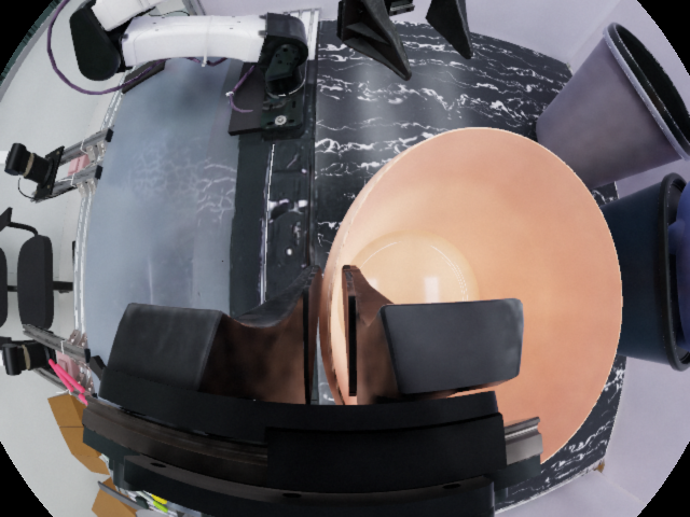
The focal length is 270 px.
- the spot at (546, 391) depth value (cm): 17.4
- the spot at (285, 379) depth (cm): 7.2
- range to the grey bucket at (608, 148) (cm): 24.6
- d(the grey bucket at (608, 148), the spot at (428, 29)) (cm): 45.9
